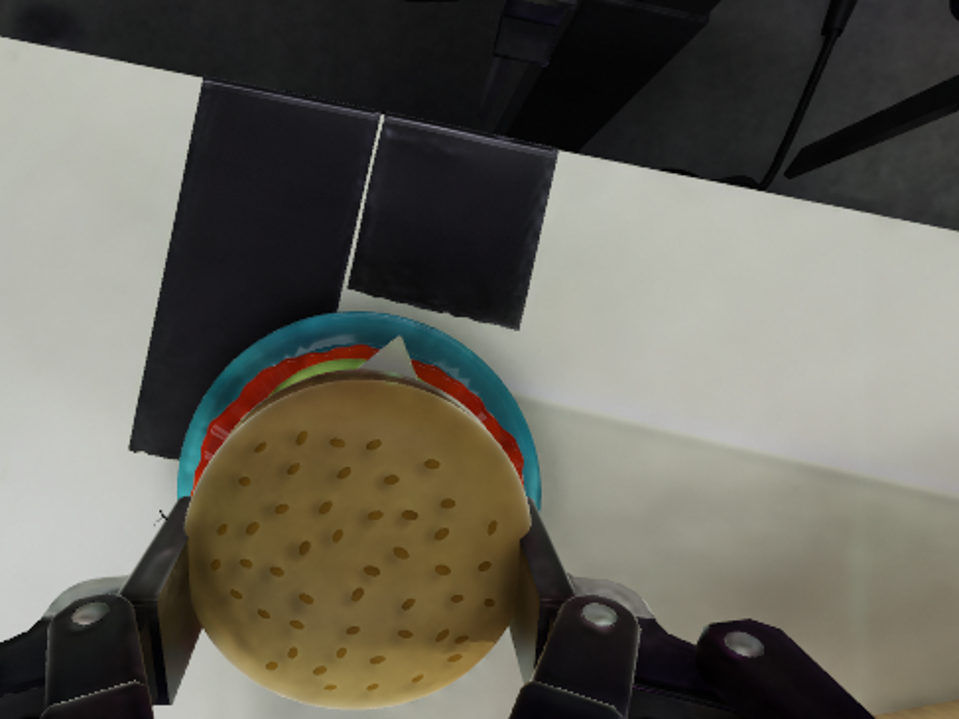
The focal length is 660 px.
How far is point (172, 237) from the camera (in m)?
0.19
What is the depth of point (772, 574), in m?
0.19
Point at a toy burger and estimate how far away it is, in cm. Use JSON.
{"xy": [394, 499], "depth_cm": 11.5}
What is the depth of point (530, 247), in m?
0.19
